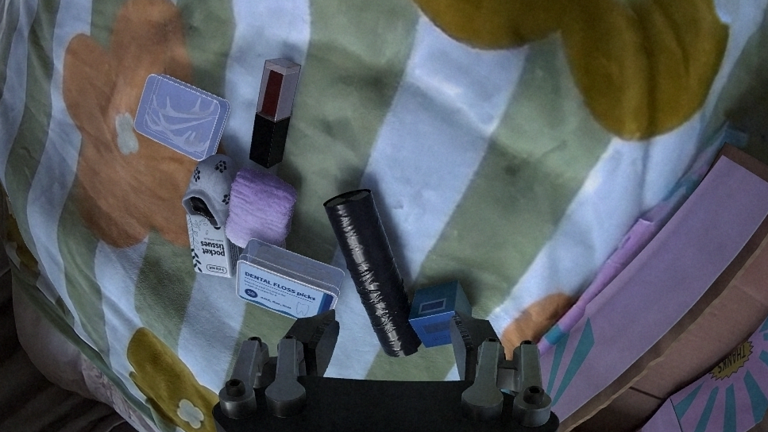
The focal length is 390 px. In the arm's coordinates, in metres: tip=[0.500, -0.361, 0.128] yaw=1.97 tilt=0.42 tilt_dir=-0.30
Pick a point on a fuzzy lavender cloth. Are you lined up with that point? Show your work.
Fuzzy lavender cloth: pixel (260, 193)
Where the gripper would land: (434, 234)
Gap right in the picture ≈ -0.132 m
Gap up in the picture ≈ 0.030 m
Picture right, in the arm's axes = (cos(yaw), sin(yaw)) = (cos(1.97), sin(1.97)) = (-0.389, 0.921)
Picture up, in the arm's axes = (-sin(yaw), cos(yaw)) = (-0.921, -0.389)
Move = gap right · picture right + gap up · picture up = -0.132 · (-0.389, 0.921) + 0.030 · (-0.921, -0.389) = (0.024, -0.133) m
New position = tip + move = (0.500, -0.361) + (0.024, -0.133) = (0.524, -0.494) m
Length of the move = √(0.024² + (-0.133)²) = 0.135 m
Lined up (within 0.02 m)? 0.135 ≥ 0.02, so no
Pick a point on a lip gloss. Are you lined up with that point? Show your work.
Lip gloss: pixel (283, 92)
Where the gripper would land: (434, 234)
Gap right in the picture ≈ -0.107 m
Gap up in the picture ≈ 0.107 m
Picture right, in the arm's axes = (cos(yaw), sin(yaw)) = (cos(1.97), sin(1.97)) = (-0.389, 0.921)
Picture up, in the arm's axes = (-sin(yaw), cos(yaw)) = (-0.921, -0.389)
Move = gap right · picture right + gap up · picture up = -0.107 · (-0.389, 0.921) + 0.107 · (-0.921, -0.389) = (-0.057, -0.140) m
New position = tip + move = (0.500, -0.361) + (-0.057, -0.140) = (0.443, -0.501) m
Length of the move = √((-0.057)² + (-0.140)²) = 0.151 m
Lined up (within 0.02 m)? 0.151 ≥ 0.02, so no
